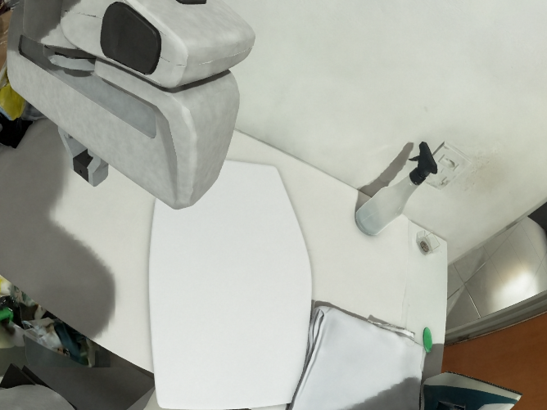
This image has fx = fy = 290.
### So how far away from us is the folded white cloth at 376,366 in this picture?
46.7 centimeters.

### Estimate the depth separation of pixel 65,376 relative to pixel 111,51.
25.1 centimeters.

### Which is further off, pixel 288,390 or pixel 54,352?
Pixel 54,352.

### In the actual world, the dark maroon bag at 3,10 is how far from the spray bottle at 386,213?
94.1 centimeters.

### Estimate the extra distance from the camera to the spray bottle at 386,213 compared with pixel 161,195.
44.5 centimeters.

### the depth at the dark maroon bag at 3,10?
31.9 centimeters.

